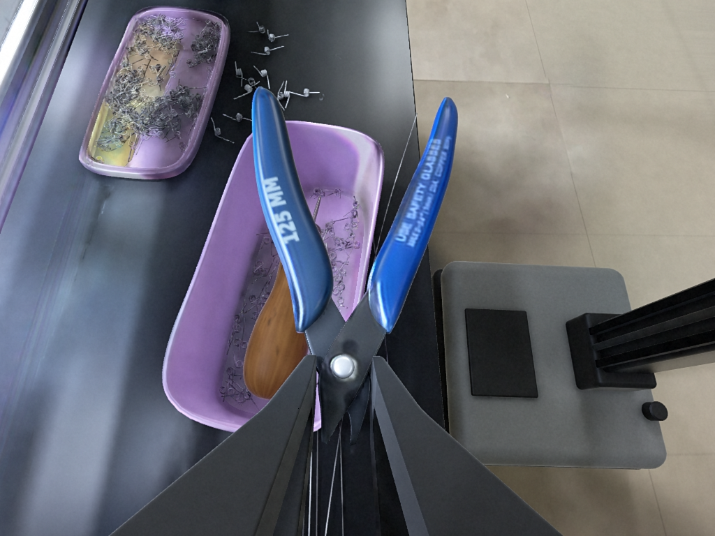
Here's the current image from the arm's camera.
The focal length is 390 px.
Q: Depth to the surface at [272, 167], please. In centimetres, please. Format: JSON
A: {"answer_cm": 13.5}
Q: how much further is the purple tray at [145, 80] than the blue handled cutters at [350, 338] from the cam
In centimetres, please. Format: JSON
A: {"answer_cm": 14.3}
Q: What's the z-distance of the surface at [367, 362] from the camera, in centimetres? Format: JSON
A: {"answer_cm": 11.4}
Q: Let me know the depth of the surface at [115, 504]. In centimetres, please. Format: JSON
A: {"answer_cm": 17.4}
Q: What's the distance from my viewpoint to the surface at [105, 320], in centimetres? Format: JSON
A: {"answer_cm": 20.4}
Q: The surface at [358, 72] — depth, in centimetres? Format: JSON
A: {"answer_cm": 28.0}
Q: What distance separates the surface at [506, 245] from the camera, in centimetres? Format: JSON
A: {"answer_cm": 122.0}
